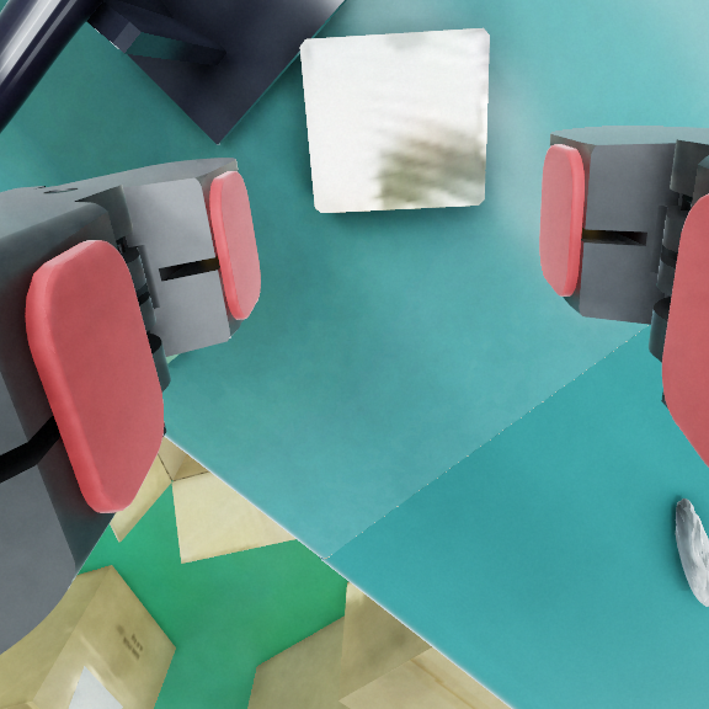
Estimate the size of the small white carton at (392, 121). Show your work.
Actual size ≈ 5.9 cm
Opposite edges: (307, 127), (487, 116)
Size in pixels = √((487 − 307)² + (127 − 116)²) = 180 px
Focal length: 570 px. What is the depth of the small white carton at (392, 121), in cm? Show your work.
Depth = focal length × actual size / size in pixels = 570 × 5.9 / 180 = 18.7 cm
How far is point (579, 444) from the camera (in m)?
0.264
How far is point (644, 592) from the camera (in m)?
0.302
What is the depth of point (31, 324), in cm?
6.2
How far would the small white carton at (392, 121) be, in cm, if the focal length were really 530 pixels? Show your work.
Depth = focal length × actual size / size in pixels = 530 × 5.9 / 180 = 17.4 cm
